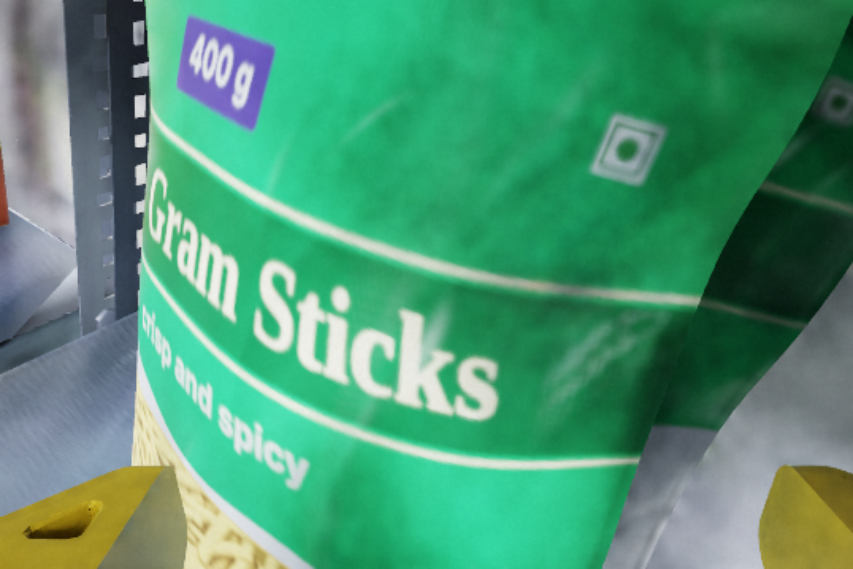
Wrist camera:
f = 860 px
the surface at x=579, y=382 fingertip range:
6.5 cm
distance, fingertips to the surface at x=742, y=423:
28.2 cm
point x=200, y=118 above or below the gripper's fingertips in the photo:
above
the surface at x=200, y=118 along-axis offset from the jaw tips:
12.2 cm
